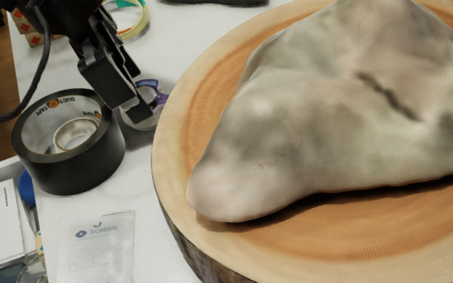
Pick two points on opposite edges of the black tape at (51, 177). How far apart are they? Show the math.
Physical size ~ 9.6 cm
Edges: (26, 169), (114, 114)
Apparent size = sqrt((114 - 26)**2 + (169 - 114)**2) = 104 px
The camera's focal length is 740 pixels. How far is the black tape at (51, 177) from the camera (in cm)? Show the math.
Distance from the camera = focal length * physical size / apparent size = 740 * 9.6 / 104 = 68.3 cm
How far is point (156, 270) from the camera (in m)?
0.622
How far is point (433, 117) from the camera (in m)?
0.537
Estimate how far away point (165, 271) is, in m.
0.620
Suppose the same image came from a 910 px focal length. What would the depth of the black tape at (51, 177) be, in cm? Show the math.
Distance from the camera = focal length * physical size / apparent size = 910 * 9.6 / 104 = 84.0 cm
